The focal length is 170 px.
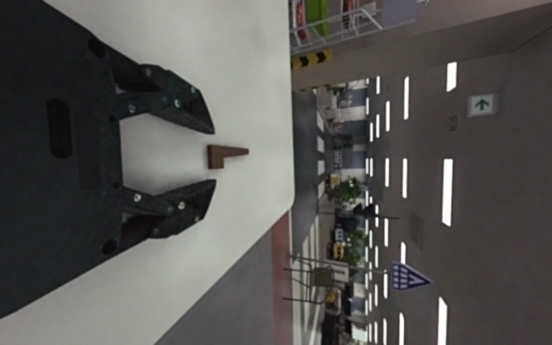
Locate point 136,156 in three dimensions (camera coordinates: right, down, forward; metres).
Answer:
(-0.105, -0.012, 0.131)

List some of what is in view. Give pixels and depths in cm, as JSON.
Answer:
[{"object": "wedge", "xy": [212, 151], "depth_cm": 19.3}]

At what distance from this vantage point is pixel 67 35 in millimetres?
51

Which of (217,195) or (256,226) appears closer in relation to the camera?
(217,195)

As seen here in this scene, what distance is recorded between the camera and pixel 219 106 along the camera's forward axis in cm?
21.6

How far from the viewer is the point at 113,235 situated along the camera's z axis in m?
0.06

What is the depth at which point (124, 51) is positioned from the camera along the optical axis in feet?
0.41

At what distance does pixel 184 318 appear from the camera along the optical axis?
3.497ft

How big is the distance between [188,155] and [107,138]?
4.54 inches

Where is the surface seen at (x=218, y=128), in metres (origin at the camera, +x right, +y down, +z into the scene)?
(-0.071, -0.055, 0.215)

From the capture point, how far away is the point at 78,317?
102 millimetres

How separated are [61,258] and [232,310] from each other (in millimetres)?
1921

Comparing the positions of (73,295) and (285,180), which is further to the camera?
(285,180)

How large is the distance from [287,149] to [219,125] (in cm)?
27.0

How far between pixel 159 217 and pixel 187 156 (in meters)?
0.08

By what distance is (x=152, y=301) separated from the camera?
0.14 m

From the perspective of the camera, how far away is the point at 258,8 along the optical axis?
1.026 ft

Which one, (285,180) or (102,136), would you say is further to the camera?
(285,180)
